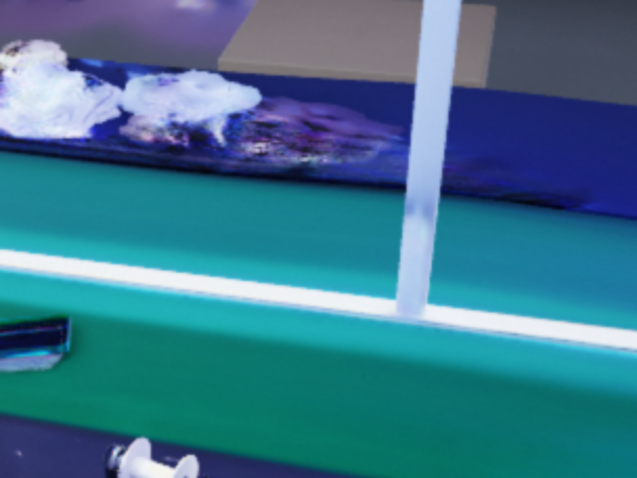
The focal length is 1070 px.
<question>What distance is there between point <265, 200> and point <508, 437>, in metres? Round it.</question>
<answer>0.7 m</answer>
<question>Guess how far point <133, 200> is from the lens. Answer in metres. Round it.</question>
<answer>1.9 m</answer>
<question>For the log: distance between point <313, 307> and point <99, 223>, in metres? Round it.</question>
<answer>0.4 m</answer>
